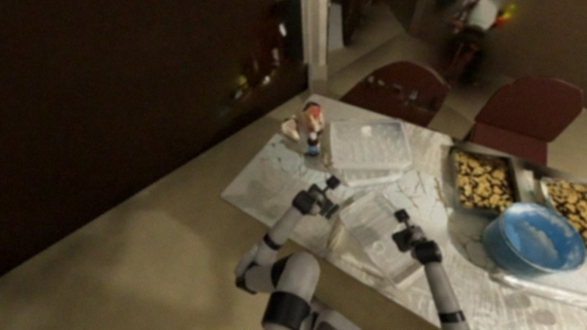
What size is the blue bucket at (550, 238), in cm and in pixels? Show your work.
Actual size ≈ 28.1 cm
Edges: (508, 272), (563, 217)
Apparent size = √((563 − 508)² + (272 − 217)²) = 78 px
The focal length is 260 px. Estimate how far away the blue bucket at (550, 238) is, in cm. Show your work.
Distance = focal length × actual size / apparent size = 260 × 28.1 / 78 = 93.7 cm
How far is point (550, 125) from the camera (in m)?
1.62
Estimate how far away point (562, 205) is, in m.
1.12
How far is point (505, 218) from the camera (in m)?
1.08
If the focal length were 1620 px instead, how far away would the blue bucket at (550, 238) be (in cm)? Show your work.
Distance = focal length × actual size / apparent size = 1620 × 28.1 / 78 = 583.6 cm
